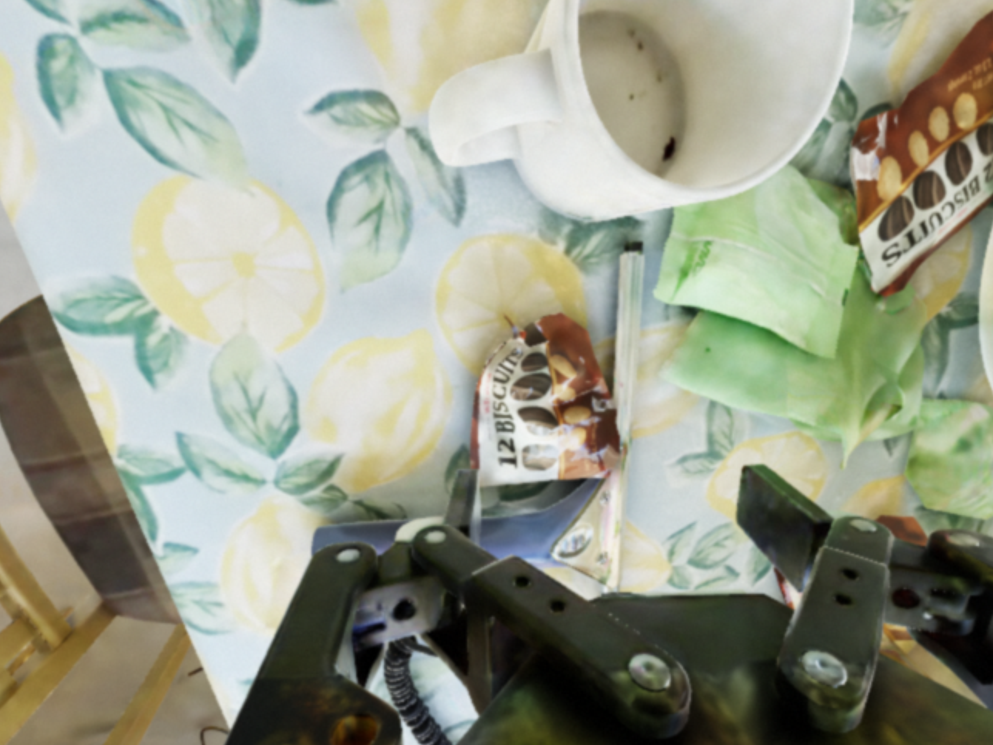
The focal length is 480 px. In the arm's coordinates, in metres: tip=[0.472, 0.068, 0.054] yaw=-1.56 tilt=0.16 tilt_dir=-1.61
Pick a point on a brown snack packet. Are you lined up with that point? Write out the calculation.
Brown snack packet: at (554, 415)
Where the gripper would land: (560, 426)
Error right in the image ~ -0.003 m
Error up in the image ~ 0.005 m
Image right, in the arm's axes = (cos(yaw), sin(yaw)) = (cos(-1.56), sin(-1.56)) = (0.011, -1.000)
Image up, in the arm's axes = (-sin(yaw), cos(yaw)) = (1.000, 0.011)
Move = error right * image right + error up * image up = -0.003 * (0.011, -1.000) + 0.005 * (1.000, 0.011) = (0.005, 0.003) m
Goal = tip + move = (0.472, 0.068) + (0.005, 0.003) = (0.477, 0.071) m
Distance to move = sqrt(0.005**2 + 0.003**2) = 0.006 m
Lined up (within 0.02 m)? 0.006 < 0.02, so yes
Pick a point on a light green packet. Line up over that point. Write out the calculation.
Light green packet: at (727, 256)
Where the gripper would land: (560, 426)
Error right in the image ~ 0.081 m
Error up in the image ~ 0.073 m
Image right, in the arm's axes = (cos(yaw), sin(yaw)) = (cos(-1.56), sin(-1.56)) = (0.011, -1.000)
Image up, in the arm's axes = (-sin(yaw), cos(yaw)) = (1.000, 0.011)
Move = error right * image right + error up * image up = 0.081 * (0.011, -1.000) + 0.073 * (1.000, 0.011) = (0.074, -0.080) m
Goal = tip + move = (0.472, 0.068) + (0.074, -0.080) = (0.546, -0.012) m
Distance to move = sqrt(0.074**2 + (-0.080)**2) = 0.109 m
Lined up already (within 0.02 m)? 0.109 >= 0.02, so no
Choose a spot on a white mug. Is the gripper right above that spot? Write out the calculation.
White mug: at (659, 48)
Where the gripper would land: (560, 426)
Error right in the image ~ 0.048 m
Error up in the image ~ 0.158 m
Image right, in the arm's axes = (cos(yaw), sin(yaw)) = (cos(-1.56), sin(-1.56)) = (0.011, -1.000)
Image up, in the arm's axes = (-sin(yaw), cos(yaw)) = (1.000, 0.011)
Move = error right * image right + error up * image up = 0.048 * (0.011, -1.000) + 0.158 * (1.000, 0.011) = (0.159, -0.046) m
Goal = tip + move = (0.472, 0.068) + (0.159, -0.046) = (0.631, 0.022) m
Distance to move = sqrt(0.159**2 + (-0.046)**2) = 0.166 m
Lined up (within 0.02 m)? 0.166 >= 0.02, so no
